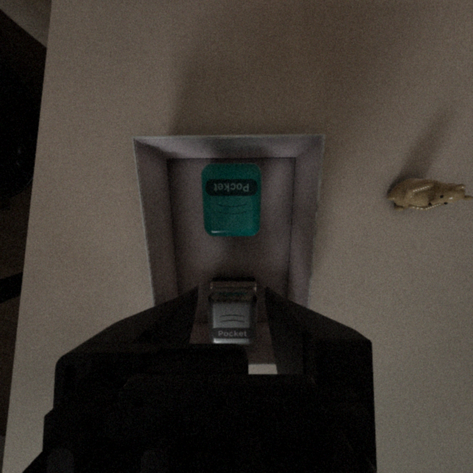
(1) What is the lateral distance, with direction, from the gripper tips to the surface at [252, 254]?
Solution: The horizontal offset in the image from the tool tip to the surface at [252, 254] is 0.019 m to the right.
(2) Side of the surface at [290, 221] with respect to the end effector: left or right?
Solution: For alignment with the surface at [290, 221], the direction of travel is right.
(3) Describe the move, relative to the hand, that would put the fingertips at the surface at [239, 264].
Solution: Expressed in the hand's own frame, the displacement to the surface at [239, 264] is 0.007 m to the right, 0.021 m up and 0.024 m forward.
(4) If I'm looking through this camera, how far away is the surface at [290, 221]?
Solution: The surface at [290, 221] has a depth from the camera of 0.153 m.
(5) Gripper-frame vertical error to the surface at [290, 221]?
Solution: The end-effector-frame vertical offset from the gripper line to the surface at [290, 221] comes out to 0.062 m up.
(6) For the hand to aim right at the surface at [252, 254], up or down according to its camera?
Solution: Judging by the wrist camera, the tool tip reaches alignment with the surface at [252, 254] by moving up.
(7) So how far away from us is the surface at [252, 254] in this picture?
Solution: In camera coordinates, the surface at [252, 254] has a depth of 0.159 m.
